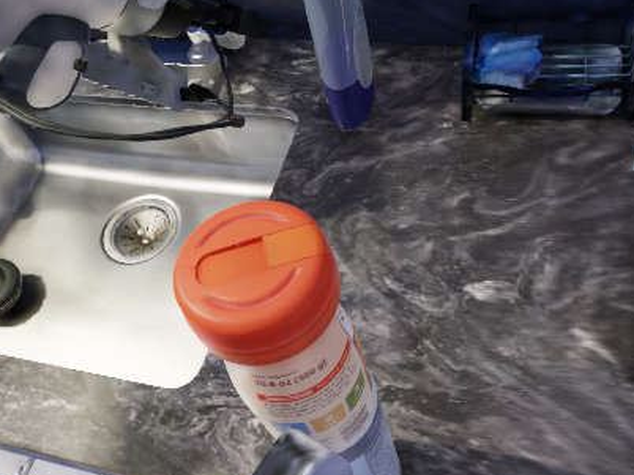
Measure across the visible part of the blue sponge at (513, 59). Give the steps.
Real size ≈ 6.8 cm
Edges: (476, 57), (540, 62)
Size in pixels = sqrt((540 - 476)^2 + (62 - 57)^2) = 64 px
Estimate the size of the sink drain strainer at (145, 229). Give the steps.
Real size ≈ 9.0 cm
Edges: (113, 245), (168, 218)
Size in pixels = sqrt((168 - 113)^2 + (245 - 218)^2) = 61 px
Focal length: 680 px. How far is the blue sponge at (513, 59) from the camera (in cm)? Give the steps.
Depth = focal length * real size / size in pixels = 680 * 6.8 / 64 = 72.2 cm
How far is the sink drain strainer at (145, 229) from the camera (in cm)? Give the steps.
Depth = focal length * real size / size in pixels = 680 * 9.0 / 61 = 100.3 cm
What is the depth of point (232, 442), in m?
0.631
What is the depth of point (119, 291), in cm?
94.0
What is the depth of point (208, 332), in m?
0.290
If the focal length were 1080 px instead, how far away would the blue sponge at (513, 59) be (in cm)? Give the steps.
Depth = focal length * real size / size in pixels = 1080 * 6.8 / 64 = 114.8 cm
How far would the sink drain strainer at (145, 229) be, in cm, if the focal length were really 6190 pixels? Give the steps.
Depth = focal length * real size / size in pixels = 6190 * 9.0 / 61 = 913.3 cm
